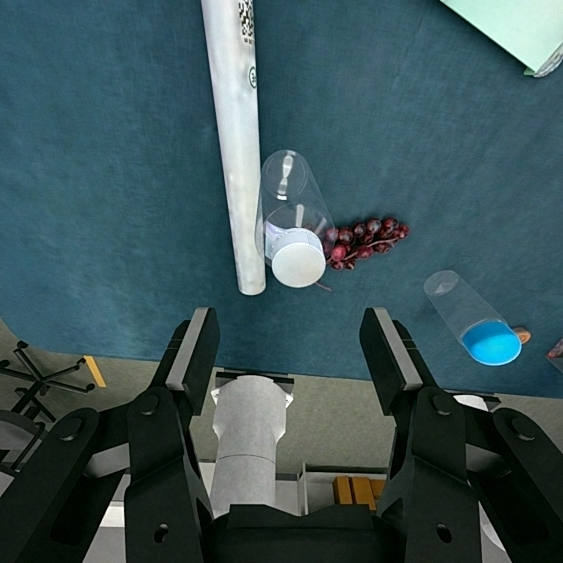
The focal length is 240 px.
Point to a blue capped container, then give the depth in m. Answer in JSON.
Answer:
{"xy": [442, 290], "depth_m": 0.338}

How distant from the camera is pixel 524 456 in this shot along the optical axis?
0.060 metres

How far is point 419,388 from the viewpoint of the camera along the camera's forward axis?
0.079 metres

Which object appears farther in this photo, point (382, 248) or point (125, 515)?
point (382, 248)

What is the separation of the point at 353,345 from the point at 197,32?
0.475m

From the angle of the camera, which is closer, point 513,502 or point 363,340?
point 513,502

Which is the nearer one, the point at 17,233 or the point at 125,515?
the point at 125,515

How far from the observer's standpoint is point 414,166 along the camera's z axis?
10.88 inches

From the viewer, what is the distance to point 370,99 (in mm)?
239

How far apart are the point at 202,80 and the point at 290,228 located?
0.645 ft

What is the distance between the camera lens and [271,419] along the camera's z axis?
483 mm

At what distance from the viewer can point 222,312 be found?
41.7cm

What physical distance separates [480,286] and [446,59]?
0.309 m

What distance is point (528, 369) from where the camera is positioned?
515mm

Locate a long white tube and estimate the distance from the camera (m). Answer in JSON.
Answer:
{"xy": [242, 192], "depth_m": 0.256}

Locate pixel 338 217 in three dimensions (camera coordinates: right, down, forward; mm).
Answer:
(74, -81, 313)

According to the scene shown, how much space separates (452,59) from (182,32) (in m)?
0.241

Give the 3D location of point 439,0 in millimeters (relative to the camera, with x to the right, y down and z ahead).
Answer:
(129, -230, 200)

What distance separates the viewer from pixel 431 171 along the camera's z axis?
0.916 feet
